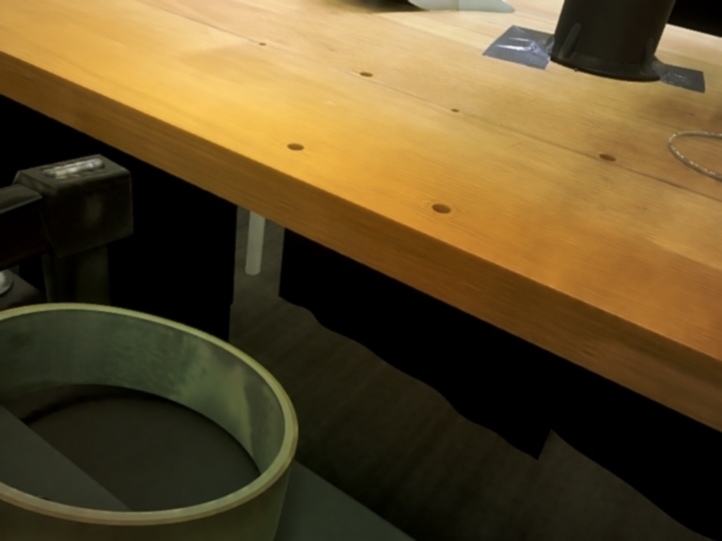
Quick one: depth of pixel column 200, row 429 in meters? Answer: 0.2m
So which is further, pixel column 415, row 465 or pixel column 299, row 308? Answer: Pixel column 299, row 308
Check whether pixel column 567, row 292 lies at a greater depth than pixel column 61, row 358. True or false? Answer: True
Please report the distance between the lens and pixel column 449, row 446. Use meters. Answer: 1.3m
Tell me if pixel column 286, row 374 is nearer to the camera than 0.7m. True or false? Answer: False
Judging from the image, how far is pixel column 299, row 308 from pixel column 61, row 358 in meters? Answer: 1.4m
